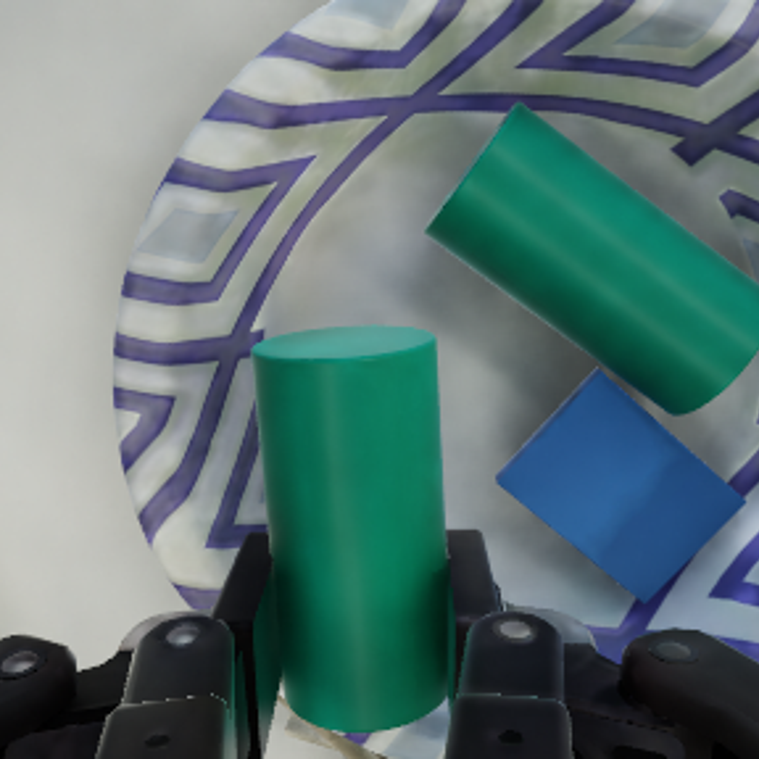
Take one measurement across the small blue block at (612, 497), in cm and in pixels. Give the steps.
Real span ≈ 2.9 cm
Opposite edges: (571, 543), (671, 432)
Span in the image = √((671 − 571)² + (543 − 432)²) = 149 px
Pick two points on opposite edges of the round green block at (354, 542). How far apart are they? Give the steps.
Real span ≈ 6.3 cm
Opposite edges: (342, 327), (365, 732)
Span in the image = √((365 − 342)² + (732 − 327)²) = 406 px
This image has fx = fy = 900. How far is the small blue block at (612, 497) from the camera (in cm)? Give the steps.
Distance = focal length × real span ÷ span in the image = 900 × 2.9 ÷ 149 = 17.5 cm
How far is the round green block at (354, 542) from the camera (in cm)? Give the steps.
Distance = focal length × real span ÷ span in the image = 900 × 6.3 ÷ 406 = 14.0 cm
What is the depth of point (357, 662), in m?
0.137
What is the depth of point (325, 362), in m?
0.127
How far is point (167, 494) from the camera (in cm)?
15.5
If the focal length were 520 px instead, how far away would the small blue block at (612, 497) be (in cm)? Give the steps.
Distance = focal length × real span ÷ span in the image = 520 × 2.9 ÷ 149 = 10.1 cm
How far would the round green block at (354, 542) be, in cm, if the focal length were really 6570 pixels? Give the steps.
Distance = focal length × real span ÷ span in the image = 6570 × 6.3 ÷ 406 = 101.9 cm
